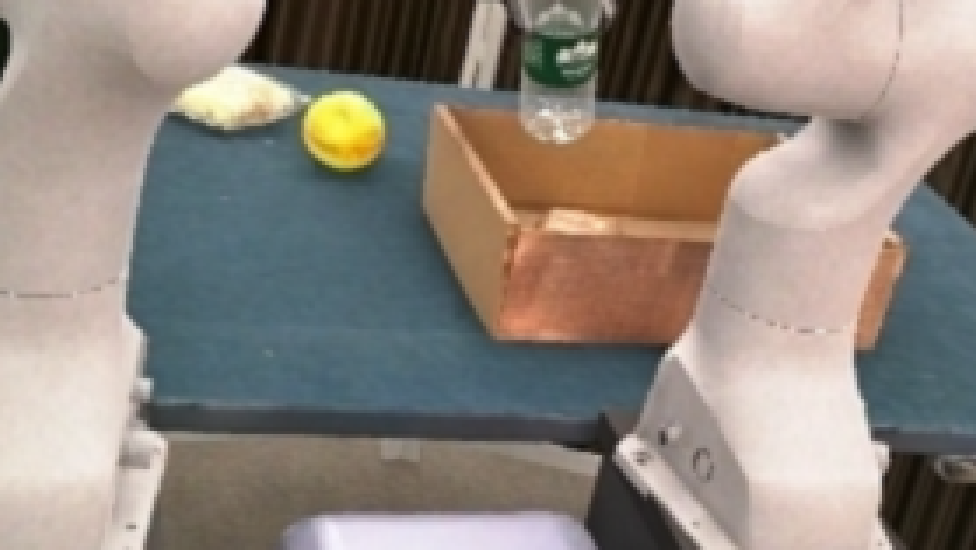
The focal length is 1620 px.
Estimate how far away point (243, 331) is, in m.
1.240
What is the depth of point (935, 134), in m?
1.065
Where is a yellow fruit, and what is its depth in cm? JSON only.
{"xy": [334, 138], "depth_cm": 153.1}
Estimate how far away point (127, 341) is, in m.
0.983
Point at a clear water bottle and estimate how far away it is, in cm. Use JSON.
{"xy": [571, 92], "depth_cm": 137.2}
